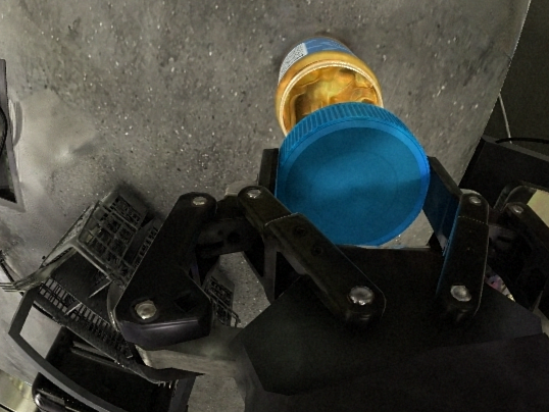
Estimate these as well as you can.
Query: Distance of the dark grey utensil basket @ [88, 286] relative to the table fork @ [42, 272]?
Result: 6.6 cm
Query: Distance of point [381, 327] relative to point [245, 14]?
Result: 29.2 cm
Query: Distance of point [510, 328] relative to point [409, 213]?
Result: 9.1 cm
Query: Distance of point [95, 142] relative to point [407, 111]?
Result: 34.3 cm
